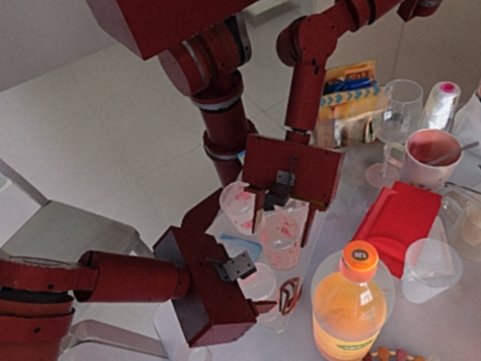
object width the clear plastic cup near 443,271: 8.7 cm
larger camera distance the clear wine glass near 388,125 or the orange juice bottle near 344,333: The clear wine glass
